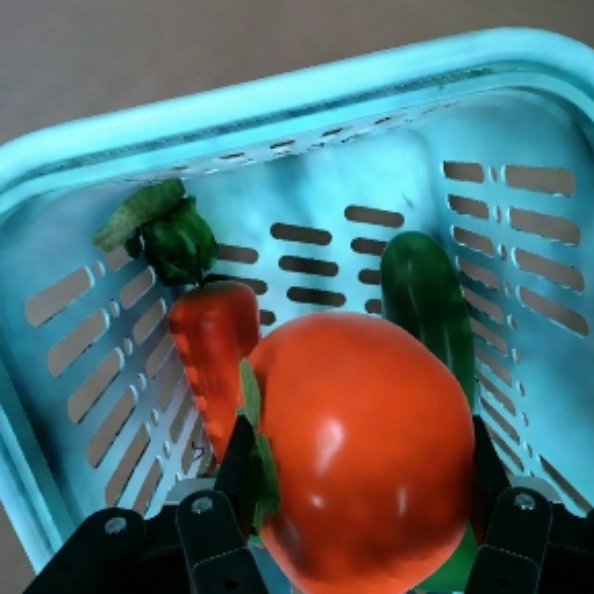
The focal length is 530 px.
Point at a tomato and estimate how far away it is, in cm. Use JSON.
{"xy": [372, 500], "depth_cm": 12.7}
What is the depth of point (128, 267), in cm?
23.6
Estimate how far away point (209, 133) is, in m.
0.136
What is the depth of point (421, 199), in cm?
29.0
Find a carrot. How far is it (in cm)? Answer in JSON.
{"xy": [203, 326], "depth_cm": 24.7}
